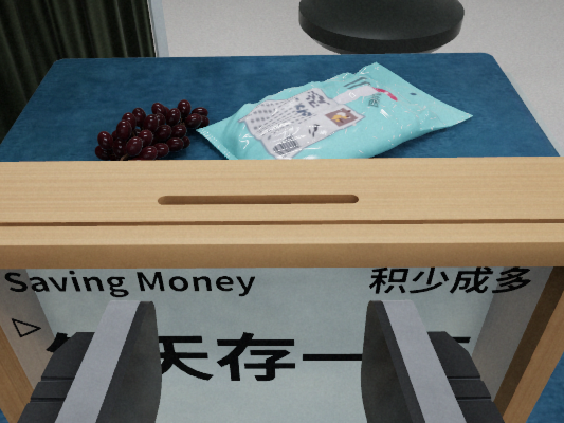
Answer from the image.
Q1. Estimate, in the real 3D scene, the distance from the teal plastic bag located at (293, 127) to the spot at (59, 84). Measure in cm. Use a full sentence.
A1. The distance separating the teal plastic bag located at (293, 127) and the spot at (59, 84) is roughly 35.5cm.

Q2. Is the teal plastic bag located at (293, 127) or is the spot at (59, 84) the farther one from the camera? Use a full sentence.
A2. Comparing how far the teal plastic bag located at (293, 127) and the spot at (59, 84) are from the camera, the farther is the spot at (59, 84).

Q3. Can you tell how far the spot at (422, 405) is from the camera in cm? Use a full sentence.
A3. The spot at (422, 405) is at a depth of 7.3cm.

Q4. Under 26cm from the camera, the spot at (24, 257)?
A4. yes

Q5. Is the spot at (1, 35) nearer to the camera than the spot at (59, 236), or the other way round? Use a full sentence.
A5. For the spot at (59, 236) versus the spot at (1, 35), closer to the camera is the spot at (59, 236).

